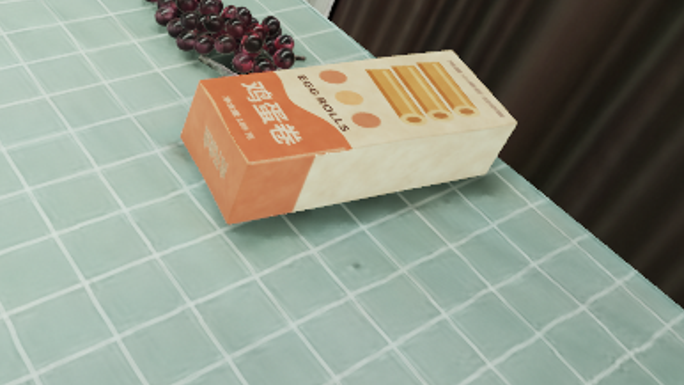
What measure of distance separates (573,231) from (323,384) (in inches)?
9.85

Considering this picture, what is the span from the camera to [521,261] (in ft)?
1.759

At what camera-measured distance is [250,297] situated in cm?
43.7

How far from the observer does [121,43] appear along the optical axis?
0.559 metres

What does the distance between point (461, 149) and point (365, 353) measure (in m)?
0.172

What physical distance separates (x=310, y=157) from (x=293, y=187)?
0.086 ft

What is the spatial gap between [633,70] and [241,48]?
40.7cm

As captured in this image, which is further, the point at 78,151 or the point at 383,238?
the point at 383,238

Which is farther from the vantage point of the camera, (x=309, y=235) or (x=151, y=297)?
(x=309, y=235)

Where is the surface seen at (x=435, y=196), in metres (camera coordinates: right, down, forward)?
(0.065, 0.002, 0.554)

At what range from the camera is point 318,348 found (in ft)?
1.410

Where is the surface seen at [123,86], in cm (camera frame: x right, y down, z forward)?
(-16.0, -7.8, 52.6)

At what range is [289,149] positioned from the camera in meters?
0.452

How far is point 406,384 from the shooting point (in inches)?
17.11

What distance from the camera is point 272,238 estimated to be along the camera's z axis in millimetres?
474

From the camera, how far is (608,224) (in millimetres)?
863
